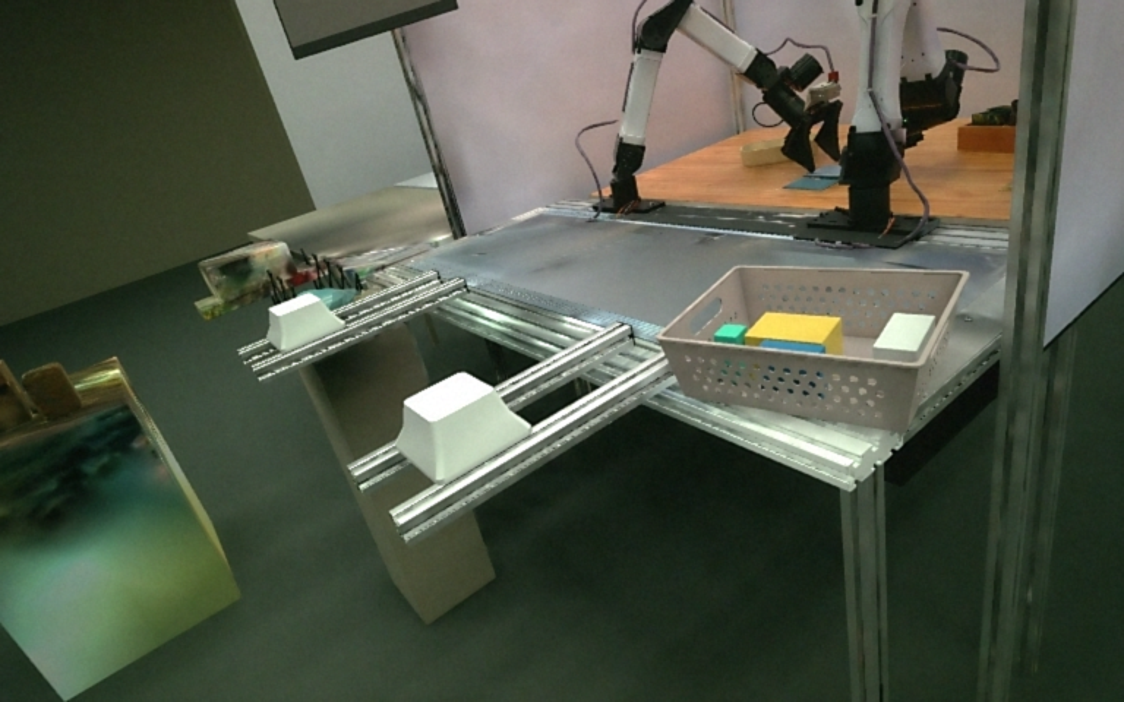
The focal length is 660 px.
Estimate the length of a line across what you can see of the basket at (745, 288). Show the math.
True size ≈ 27.4 cm
Opposite edges: (658, 342), (943, 352)
Apparent size = √((943 − 658)² + (352 − 342)²) = 285 px
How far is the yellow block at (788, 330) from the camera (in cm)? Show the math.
True size ≈ 9.4 cm
Opposite edges: (752, 327), (842, 336)
Apparent size = √((842 − 752)² + (336 − 327)²) = 90 px
Depth = focal length × true size ÷ apparent size = 660 × 9.4 ÷ 90 = 68.9 cm
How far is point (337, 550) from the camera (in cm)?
189.2
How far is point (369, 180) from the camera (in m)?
2.82
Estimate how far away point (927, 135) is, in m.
1.56
